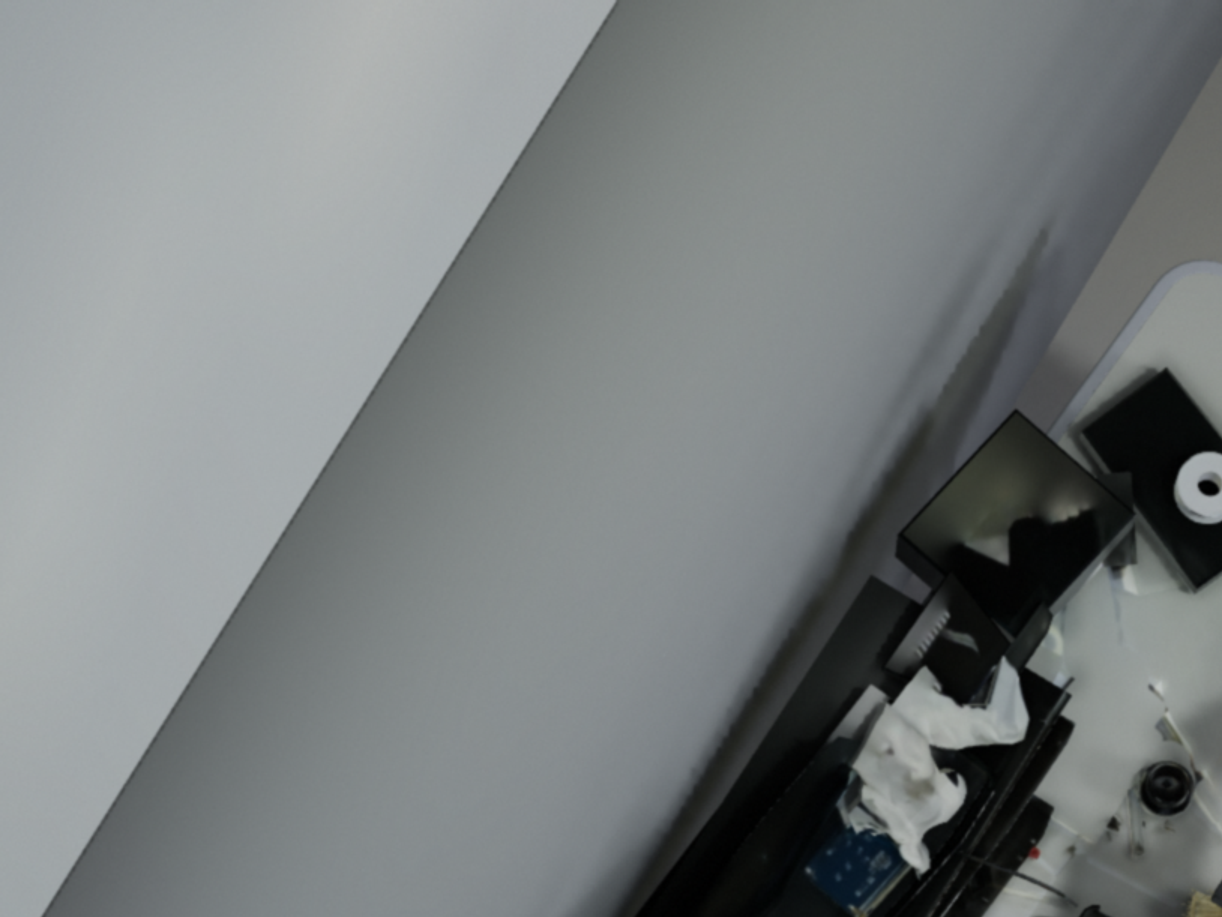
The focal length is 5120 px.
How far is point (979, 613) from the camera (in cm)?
438.7
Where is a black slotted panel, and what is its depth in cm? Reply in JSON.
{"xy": [957, 665], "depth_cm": 438.2}
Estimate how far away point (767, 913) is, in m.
4.330
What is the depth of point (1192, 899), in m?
4.420
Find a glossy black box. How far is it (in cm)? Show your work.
Location: (1021, 556)
Edge pixels: (961, 466), (1086, 583)
Apparent size = √((1086 − 961)² + (583 − 466)²) = 171 px
True size ≈ 15.0 cm
Depth = focal length × true size ÷ apparent size = 5120 × 15.0 ÷ 171 = 449.1 cm
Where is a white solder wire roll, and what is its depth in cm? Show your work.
Location: (1218, 470)
Edge pixels: (1197, 522), (1220, 453)
Apparent size = √((1220 − 1197)² + (522 − 453)²) = 73 px
True size ≈ 6.4 cm
Depth = focal length × true size ÷ apparent size = 5120 × 6.4 ÷ 73 = 448.9 cm
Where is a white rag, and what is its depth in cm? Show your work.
Location: (904, 799)
Edge pixels: (851, 764), (951, 817)
Apparent size = √((951 − 851)² + (817 − 764)²) = 113 px
True size ≈ 9.6 cm
Depth = focal length × true size ÷ apparent size = 5120 × 9.6 ÷ 113 = 435.0 cm
